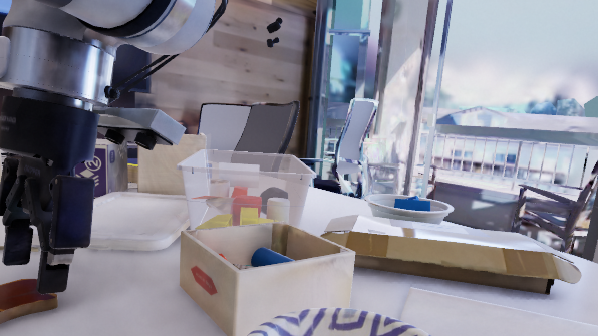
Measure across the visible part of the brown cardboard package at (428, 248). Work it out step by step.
Physical size ≈ 31.1 cm
Endpoints: (323, 233), (579, 270)
Apparent size = sqrt((579 - 323)^2 + (270 - 233)^2) = 259 px
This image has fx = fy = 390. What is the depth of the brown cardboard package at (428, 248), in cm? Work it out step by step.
Distance from the camera = focal length * physical size / apparent size = 390 * 31.1 / 259 = 46.8 cm
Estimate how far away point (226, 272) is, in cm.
33.1
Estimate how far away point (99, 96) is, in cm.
35.4
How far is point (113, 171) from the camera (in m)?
0.841
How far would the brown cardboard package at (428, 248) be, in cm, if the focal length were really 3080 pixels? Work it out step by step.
Distance from the camera = focal length * physical size / apparent size = 3080 * 31.1 / 259 = 369.8 cm
